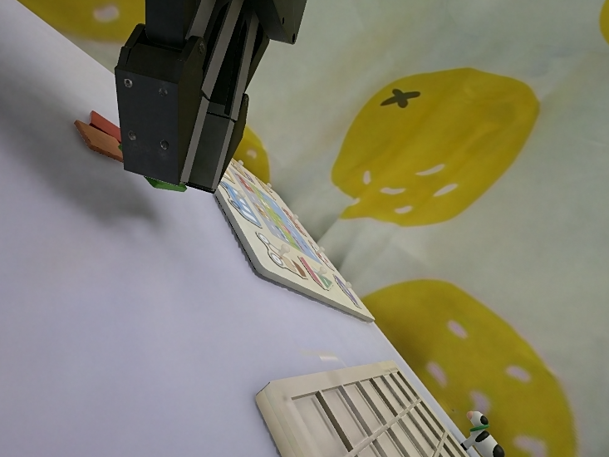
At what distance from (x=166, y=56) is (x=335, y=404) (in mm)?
171

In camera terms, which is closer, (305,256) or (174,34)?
(174,34)

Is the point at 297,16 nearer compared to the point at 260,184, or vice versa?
the point at 297,16

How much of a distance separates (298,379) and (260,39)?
0.183m

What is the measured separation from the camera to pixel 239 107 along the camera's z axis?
16.1cm

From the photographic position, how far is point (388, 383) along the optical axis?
9.32 inches

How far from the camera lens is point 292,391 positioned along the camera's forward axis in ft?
0.425

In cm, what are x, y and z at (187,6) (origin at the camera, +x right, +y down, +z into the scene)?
(-4.2, -8.0, 10.9)

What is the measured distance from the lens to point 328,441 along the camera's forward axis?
0.128 metres

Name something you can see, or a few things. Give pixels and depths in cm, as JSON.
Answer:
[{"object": "orange square tile", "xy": [87, 132], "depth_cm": 17.7}]

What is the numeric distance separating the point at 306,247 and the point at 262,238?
0.140 meters

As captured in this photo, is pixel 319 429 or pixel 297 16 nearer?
pixel 319 429

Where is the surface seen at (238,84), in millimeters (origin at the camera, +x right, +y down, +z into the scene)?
(-33, -72, 152)

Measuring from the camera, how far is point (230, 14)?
0.127 m

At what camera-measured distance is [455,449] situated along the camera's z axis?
0.819 ft

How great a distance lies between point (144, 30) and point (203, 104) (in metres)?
0.032

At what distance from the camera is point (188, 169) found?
0.430ft

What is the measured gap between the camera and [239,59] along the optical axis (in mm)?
148
